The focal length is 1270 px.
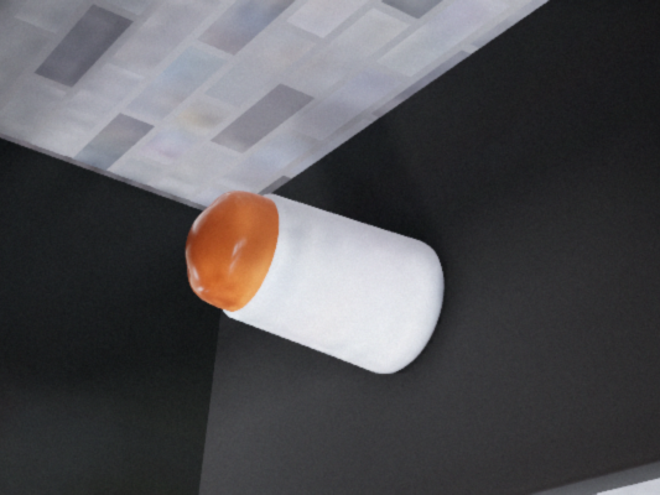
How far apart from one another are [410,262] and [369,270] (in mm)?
13

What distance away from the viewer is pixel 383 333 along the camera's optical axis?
0.301 m

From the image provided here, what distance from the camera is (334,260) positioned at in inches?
11.55

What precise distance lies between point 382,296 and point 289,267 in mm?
25

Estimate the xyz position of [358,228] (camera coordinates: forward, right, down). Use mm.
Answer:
(304, 7, -5)

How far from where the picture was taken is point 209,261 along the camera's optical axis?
0.288m

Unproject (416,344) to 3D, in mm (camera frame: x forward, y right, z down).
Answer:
(305, 21, 23)

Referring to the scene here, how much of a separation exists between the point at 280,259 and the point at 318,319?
0.019 metres

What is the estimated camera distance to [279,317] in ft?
0.964

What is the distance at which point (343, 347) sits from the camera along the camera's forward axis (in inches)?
11.95

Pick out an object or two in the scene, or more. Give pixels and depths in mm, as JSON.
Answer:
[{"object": "white shaker", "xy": [360, 303], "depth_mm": 297}]

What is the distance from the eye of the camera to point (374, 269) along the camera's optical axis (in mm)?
298

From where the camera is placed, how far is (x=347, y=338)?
301 mm

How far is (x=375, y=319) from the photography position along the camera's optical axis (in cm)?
29.9
